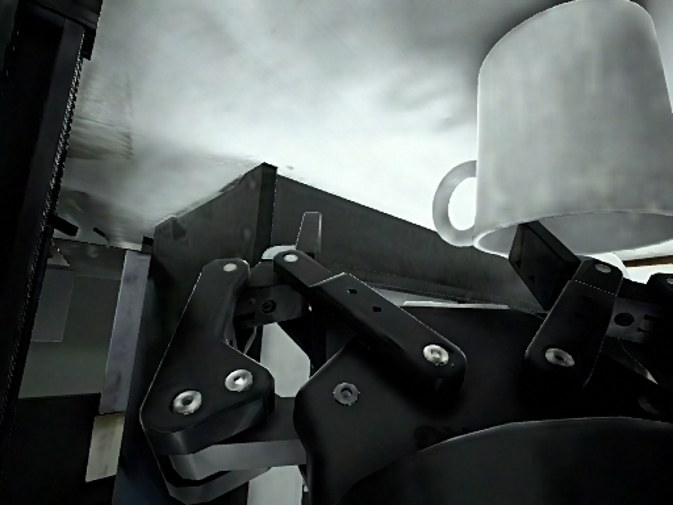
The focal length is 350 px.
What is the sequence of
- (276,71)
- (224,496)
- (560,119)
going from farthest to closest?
(224,496) > (276,71) > (560,119)

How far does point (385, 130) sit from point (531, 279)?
0.416 ft

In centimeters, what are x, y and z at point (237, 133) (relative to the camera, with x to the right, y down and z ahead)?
(-6.5, -7.8, 23.3)

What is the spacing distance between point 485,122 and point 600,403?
4.37 inches

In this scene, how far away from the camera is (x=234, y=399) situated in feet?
0.224

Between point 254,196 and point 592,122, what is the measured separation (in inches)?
8.54

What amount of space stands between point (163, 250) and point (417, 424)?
0.429m

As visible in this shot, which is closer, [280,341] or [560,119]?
[560,119]

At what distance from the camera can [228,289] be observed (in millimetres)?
98

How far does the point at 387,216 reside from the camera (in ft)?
1.243

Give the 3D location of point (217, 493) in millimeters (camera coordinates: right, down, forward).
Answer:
(-26, 52, 76)

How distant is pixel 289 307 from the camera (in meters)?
0.117

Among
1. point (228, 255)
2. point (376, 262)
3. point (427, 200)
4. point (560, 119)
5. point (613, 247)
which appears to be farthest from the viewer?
point (376, 262)

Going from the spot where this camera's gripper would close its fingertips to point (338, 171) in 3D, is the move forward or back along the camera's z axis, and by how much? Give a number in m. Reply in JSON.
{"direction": "forward", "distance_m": 0.114}

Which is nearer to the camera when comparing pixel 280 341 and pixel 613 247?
pixel 613 247

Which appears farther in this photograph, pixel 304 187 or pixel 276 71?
pixel 304 187

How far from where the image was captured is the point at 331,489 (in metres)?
0.056

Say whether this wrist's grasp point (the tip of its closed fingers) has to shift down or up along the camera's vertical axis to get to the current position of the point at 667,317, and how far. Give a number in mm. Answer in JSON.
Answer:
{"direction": "down", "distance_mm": 34}

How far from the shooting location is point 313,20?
0.143m

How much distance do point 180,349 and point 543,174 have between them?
0.393 feet

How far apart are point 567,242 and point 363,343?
13.3 centimetres

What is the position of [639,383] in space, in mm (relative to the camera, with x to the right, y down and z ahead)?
(66, 28, 77)

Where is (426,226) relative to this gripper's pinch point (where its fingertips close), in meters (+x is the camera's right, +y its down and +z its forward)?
(0.071, -0.017, 0.253)

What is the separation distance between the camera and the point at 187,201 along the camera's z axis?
37.8 cm

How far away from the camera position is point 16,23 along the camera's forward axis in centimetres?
10.3

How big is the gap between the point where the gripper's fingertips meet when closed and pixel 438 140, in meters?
0.088

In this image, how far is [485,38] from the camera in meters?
0.148
